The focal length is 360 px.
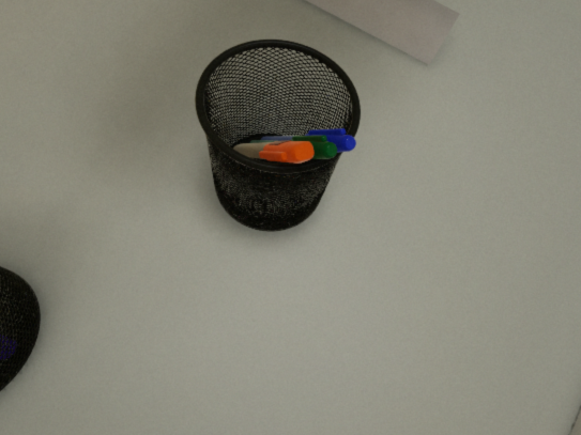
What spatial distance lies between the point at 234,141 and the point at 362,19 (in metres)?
0.197

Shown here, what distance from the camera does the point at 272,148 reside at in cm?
18.4

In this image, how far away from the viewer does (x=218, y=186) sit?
237mm

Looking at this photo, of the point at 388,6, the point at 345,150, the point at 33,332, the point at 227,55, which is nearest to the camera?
the point at 345,150

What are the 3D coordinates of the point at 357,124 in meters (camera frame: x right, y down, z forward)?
(0.037, -0.051, 0.190)

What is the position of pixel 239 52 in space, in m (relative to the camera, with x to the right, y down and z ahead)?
(-0.029, -0.096, 0.202)

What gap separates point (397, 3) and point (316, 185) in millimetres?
245

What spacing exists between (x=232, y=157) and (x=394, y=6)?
0.903 ft

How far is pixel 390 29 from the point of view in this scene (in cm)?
34.7

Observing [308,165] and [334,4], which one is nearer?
[308,165]

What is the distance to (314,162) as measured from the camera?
0.581 ft

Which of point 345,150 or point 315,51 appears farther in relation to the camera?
point 315,51

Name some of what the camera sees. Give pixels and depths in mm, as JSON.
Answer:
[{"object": "white tent name card", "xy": [384, 8], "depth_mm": 341}, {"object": "black mesh pen holder", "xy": [281, 197], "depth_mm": 210}, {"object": "highlighter", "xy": [305, 151], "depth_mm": 160}]

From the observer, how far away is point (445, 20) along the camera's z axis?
0.328 meters

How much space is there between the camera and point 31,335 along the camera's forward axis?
0.217 metres

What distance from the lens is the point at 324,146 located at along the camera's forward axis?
0.522ft

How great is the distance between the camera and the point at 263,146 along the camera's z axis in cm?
20.0
